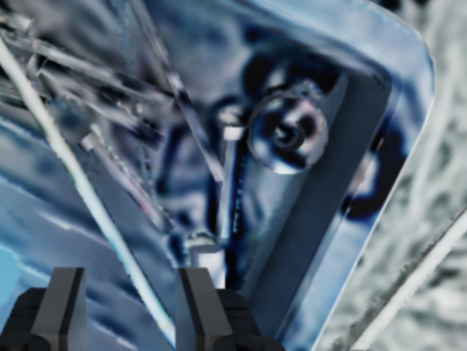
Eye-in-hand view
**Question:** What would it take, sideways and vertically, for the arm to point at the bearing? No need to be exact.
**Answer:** 4 centimeters to the right and 3 centimeters up to line up with the bearing.

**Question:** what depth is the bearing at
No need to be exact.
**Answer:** Looks like 21 centimeters.

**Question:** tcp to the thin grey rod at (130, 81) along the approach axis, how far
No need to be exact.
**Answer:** About 8 centimeters, forward only.

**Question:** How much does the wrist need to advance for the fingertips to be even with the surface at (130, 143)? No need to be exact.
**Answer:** Around 8 centimeters forward.

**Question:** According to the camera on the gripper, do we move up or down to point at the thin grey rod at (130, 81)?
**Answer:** The gripper should go up.

